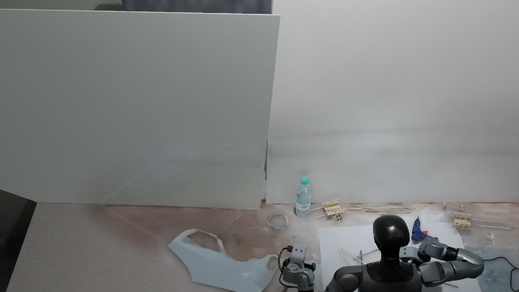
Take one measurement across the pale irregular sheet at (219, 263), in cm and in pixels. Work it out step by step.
Actual span ≈ 45.7 cm
Edge pixels: (168, 246), (270, 280)
Span in the image = √((270 - 168)² + (280 - 246)²) = 108 px
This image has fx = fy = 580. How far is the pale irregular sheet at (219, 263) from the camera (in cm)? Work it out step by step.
Depth = focal length · actual span / span in the image = 580 · 45.7 / 108 = 245.4 cm
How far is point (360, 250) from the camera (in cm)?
242.0
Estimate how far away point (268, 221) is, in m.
2.51
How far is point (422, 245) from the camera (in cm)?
215.0
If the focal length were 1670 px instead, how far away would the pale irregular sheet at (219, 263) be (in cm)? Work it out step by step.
Depth = focal length · actual span / span in the image = 1670 · 45.7 / 108 = 706.7 cm
